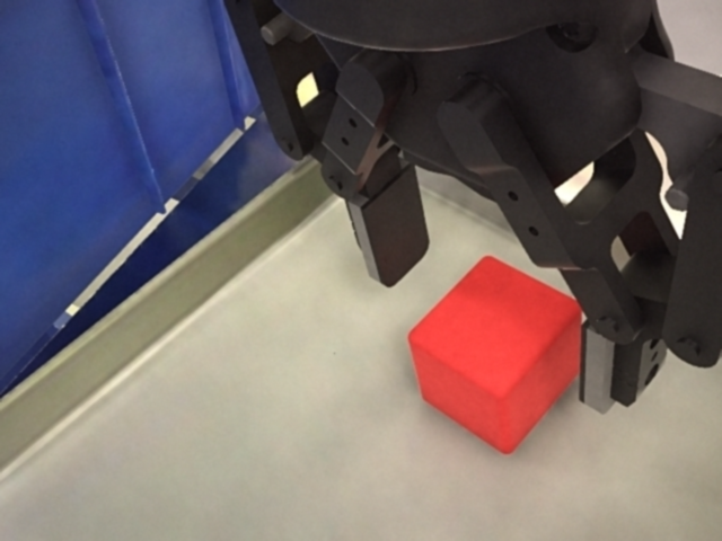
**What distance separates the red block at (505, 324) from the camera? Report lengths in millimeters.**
235 mm

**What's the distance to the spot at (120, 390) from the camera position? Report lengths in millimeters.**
293 mm

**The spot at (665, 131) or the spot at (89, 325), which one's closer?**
the spot at (665, 131)

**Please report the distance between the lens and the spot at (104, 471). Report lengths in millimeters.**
272 mm

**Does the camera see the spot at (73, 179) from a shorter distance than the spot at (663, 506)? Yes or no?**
no

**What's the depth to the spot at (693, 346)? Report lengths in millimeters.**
163 mm

